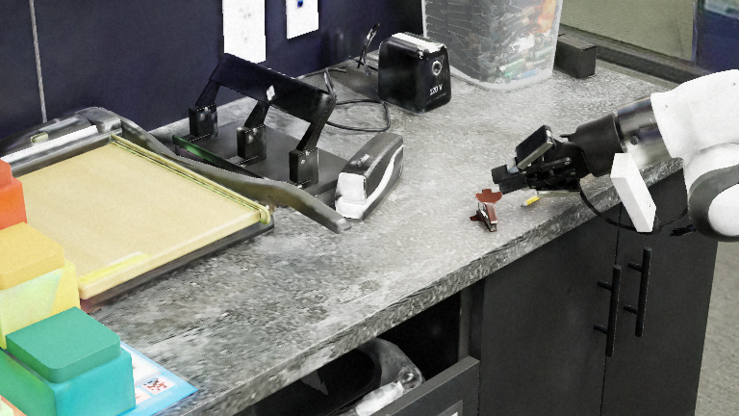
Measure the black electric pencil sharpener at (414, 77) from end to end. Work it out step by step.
Physical size ≈ 13.3 cm
Edges: (414, 33), (414, 113)
Apparent size = 113 - 33 = 80 px
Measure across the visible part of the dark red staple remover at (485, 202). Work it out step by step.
Physical size ≈ 4.7 cm
Edges: (483, 223), (488, 188)
Apparent size = √((488 - 483)² + (223 - 188)²) = 35 px
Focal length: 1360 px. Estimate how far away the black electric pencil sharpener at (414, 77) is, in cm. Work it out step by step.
Distance = focal length · physical size / apparent size = 1360 · 13.3 / 80 = 226.1 cm
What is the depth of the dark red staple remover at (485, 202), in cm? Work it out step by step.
Distance = focal length · physical size / apparent size = 1360 · 4.7 / 35 = 182.6 cm
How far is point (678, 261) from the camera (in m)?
2.200
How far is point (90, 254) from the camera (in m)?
1.648
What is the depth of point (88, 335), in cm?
142.1
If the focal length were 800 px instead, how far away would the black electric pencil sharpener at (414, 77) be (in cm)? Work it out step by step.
Distance = focal length · physical size / apparent size = 800 · 13.3 / 80 = 133.0 cm
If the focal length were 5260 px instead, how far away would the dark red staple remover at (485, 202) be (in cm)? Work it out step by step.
Distance = focal length · physical size / apparent size = 5260 · 4.7 / 35 = 706.3 cm
